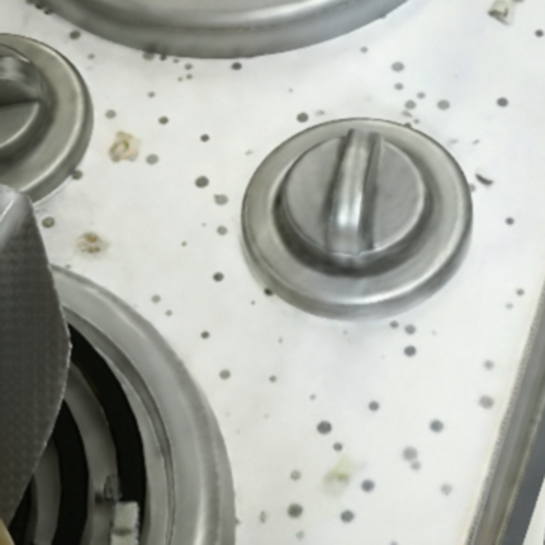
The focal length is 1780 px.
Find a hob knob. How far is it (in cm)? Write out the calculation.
Position in the image: (324, 208)
Edge pixels: (288, 234), (419, 169)
Apparent span = √((419 - 288)² + (234 - 169)²) = 146 px
Real span ≈ 3.4 cm
Distance from the camera = focal length · real span / apparent span = 1780 · 3.4 / 146 = 41.5 cm
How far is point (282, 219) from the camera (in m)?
0.409
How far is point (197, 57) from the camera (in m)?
0.443
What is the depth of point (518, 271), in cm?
40.6
